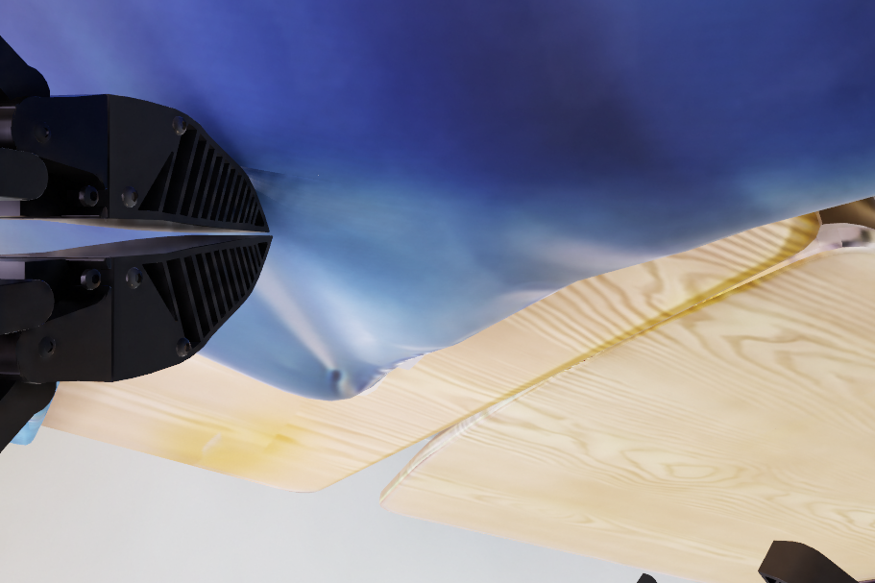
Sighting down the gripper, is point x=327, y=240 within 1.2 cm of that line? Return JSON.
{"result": false}

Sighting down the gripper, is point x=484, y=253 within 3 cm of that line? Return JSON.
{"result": false}

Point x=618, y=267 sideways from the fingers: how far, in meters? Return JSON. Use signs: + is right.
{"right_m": 0.106}

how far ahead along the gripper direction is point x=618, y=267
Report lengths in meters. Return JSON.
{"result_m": 0.033}

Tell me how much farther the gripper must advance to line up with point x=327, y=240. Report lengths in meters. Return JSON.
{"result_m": 0.017}

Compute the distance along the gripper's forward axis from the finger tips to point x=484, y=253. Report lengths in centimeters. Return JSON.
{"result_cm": 1.4}

